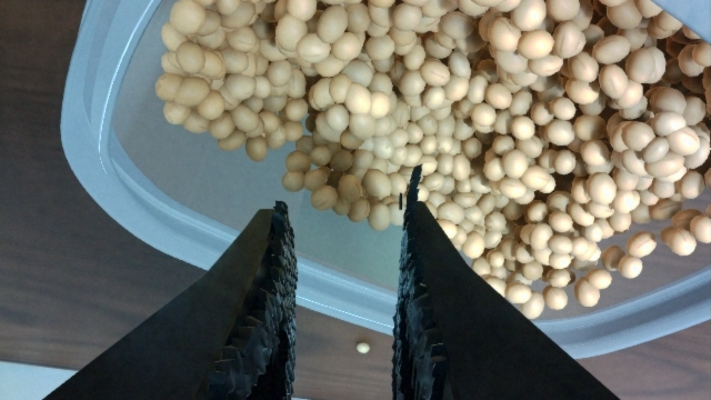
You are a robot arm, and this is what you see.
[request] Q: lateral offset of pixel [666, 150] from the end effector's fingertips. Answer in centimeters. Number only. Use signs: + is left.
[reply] -7.2
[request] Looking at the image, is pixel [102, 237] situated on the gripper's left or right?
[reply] left
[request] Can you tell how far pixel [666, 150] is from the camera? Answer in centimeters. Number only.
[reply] 13.9
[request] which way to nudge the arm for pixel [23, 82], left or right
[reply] left
